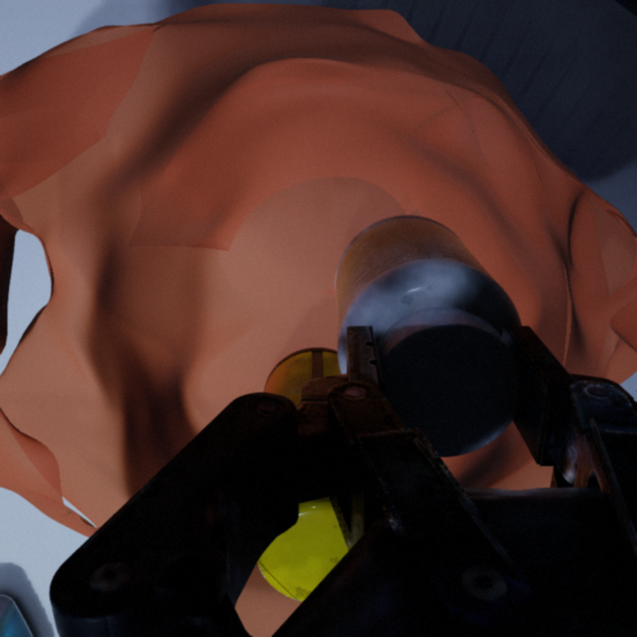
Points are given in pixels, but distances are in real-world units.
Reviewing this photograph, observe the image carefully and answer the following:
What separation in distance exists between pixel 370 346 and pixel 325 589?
0.263 ft

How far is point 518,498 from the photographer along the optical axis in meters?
0.095

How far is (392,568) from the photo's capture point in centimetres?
8.2

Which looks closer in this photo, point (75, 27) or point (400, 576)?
point (400, 576)

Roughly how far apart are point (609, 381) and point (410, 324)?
4.9cm

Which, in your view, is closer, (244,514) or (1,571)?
(244,514)

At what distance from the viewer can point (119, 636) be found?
0.243ft

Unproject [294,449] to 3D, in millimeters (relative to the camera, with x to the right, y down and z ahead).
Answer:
(-5, 26, 118)

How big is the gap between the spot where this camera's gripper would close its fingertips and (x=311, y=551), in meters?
0.070

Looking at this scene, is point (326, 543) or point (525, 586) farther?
point (326, 543)

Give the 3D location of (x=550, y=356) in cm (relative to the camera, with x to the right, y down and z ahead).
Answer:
(5.7, 0.9, 14.6)

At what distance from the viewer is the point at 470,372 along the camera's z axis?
5.97 inches

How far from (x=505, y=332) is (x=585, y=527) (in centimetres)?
8.1

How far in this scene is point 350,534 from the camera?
11.4cm

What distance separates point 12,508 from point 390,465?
0.282m

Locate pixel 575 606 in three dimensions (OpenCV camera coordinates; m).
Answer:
(0.033, 0.037, 0.076)

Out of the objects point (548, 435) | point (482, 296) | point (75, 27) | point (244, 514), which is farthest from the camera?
point (75, 27)

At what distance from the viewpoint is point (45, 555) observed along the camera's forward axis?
1.040 feet

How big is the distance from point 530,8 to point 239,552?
222mm

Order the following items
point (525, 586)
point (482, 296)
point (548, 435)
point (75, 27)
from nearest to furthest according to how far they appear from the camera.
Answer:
point (525, 586) → point (548, 435) → point (482, 296) → point (75, 27)

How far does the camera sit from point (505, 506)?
94 mm

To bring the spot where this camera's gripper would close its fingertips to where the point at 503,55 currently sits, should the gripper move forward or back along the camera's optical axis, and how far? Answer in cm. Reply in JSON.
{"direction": "forward", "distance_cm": 6.1}

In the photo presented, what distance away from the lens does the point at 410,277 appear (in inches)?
6.54

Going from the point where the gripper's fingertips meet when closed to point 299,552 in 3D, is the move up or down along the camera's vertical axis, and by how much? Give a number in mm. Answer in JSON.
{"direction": "down", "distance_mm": 60}

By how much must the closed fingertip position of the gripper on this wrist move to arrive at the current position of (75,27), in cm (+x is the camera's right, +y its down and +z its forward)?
(-12.7, -12.3, 5.6)

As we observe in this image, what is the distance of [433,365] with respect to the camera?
5.95 inches

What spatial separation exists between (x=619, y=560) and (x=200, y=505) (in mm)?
61
